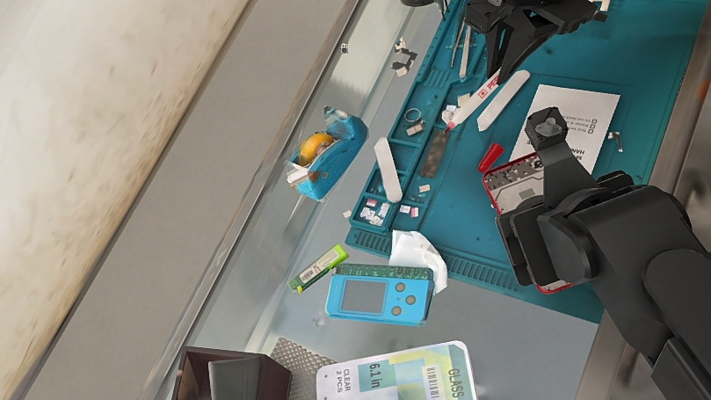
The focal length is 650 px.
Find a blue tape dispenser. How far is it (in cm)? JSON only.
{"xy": [322, 167], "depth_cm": 80.2}
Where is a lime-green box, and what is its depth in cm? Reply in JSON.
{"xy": [296, 287], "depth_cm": 78.6}
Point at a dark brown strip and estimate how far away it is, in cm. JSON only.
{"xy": [434, 148], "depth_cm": 80.6}
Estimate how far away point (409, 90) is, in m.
0.852
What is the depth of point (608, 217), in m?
0.447
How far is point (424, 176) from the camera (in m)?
0.795
